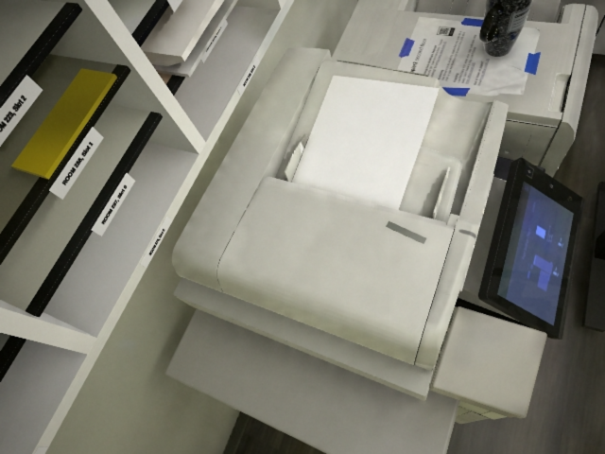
Input: Depth reading at the surface at (391, 298)? Tell me briefly.
Output: About 62.9 cm from the camera.
Input: So how far away from us is the document feeder at (340, 265) in this picture? Tell me briefly.
Output: About 66.8 cm.
Input: The surface at (406, 229) vs the surface at (593, 91), which is nearer the lens? Tell me briefly.
Output: The surface at (406, 229) is nearer.
Input: What's farther from the viewpoint: the surface at (579, 190) or the surface at (317, 357)? Tell me briefly.
Output: The surface at (579, 190).
Input: Need depth of the surface at (327, 3) from the camera. Tell me briefly.
Output: 142.0 cm or so.
Input: Tell me the distance between the camera and the surface at (318, 25). Tell me briefly.
Output: The camera is 139.7 cm from the surface at (318, 25).
